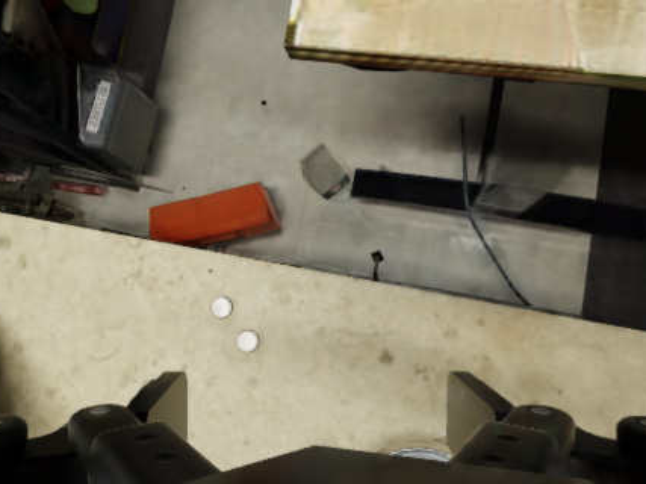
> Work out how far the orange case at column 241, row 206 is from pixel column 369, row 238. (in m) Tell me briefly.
That's roughly 0.32m.
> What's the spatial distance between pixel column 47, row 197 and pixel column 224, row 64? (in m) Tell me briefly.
Looks like 0.61m.
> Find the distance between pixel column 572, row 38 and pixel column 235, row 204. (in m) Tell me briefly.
My estimate is 0.90m.
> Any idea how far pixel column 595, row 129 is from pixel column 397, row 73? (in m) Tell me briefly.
Estimated: 0.49m.
